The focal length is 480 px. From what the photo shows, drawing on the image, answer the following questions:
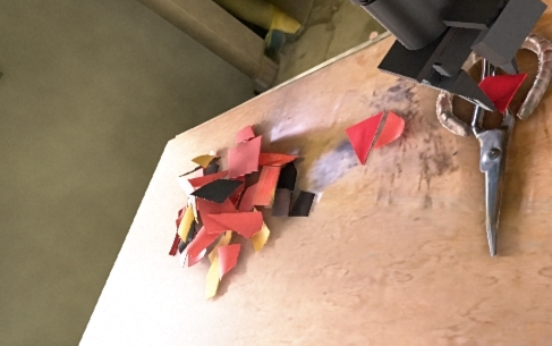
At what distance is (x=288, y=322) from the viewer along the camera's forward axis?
0.554 metres

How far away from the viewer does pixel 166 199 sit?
1048mm

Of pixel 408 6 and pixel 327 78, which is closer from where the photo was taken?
pixel 408 6

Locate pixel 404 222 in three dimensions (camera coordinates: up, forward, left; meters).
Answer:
(-0.051, 0.476, -0.133)

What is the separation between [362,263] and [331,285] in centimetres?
4.7

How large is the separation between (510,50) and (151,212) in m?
0.911

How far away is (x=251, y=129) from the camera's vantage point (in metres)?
0.846

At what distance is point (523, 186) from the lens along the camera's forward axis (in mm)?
379

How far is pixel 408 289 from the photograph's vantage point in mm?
433

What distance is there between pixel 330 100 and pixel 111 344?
585mm

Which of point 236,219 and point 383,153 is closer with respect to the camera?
point 383,153

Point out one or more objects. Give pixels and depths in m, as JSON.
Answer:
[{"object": "scissors", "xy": [492, 149], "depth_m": 0.407}]

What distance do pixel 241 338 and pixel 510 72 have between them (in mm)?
441

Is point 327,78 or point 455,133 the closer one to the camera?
point 455,133

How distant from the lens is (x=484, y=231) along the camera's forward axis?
0.392 meters

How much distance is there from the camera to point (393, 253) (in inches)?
18.46

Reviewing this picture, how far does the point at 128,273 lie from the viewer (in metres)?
1.015

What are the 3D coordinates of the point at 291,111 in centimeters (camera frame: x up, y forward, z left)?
(10.0, 78.7, -3.1)
